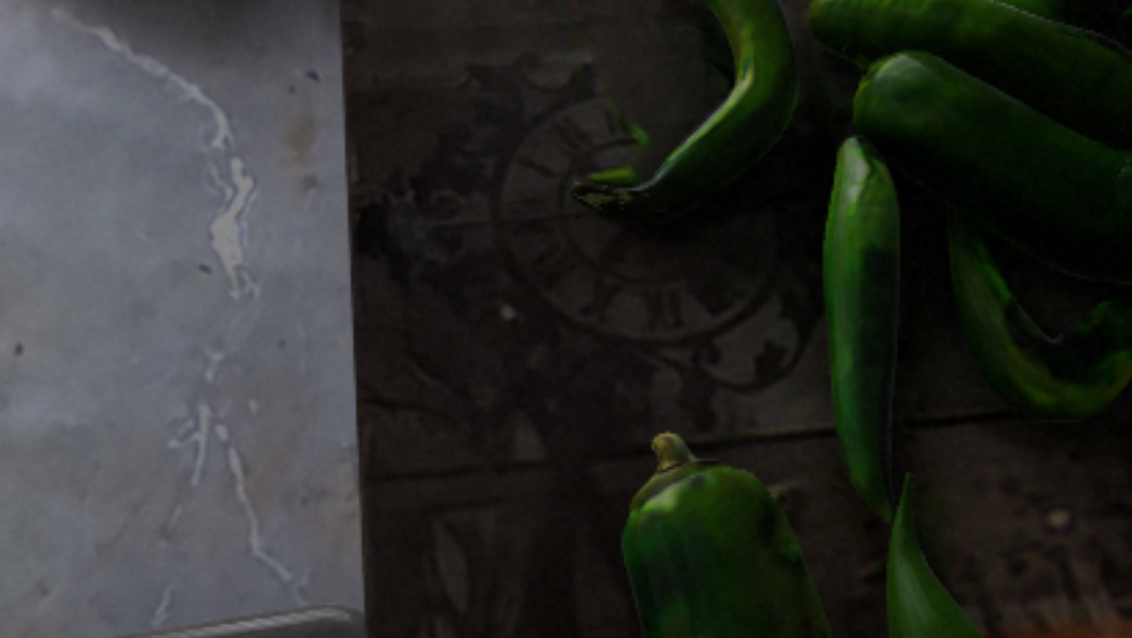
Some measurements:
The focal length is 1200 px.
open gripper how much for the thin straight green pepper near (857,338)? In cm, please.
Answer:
1.5
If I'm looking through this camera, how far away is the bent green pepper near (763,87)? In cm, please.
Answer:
29.8
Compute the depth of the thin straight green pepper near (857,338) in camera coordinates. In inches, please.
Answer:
10.3
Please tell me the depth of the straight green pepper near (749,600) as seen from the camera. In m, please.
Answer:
0.191
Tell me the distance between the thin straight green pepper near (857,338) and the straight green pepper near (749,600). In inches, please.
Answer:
3.5
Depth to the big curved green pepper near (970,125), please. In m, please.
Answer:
0.275
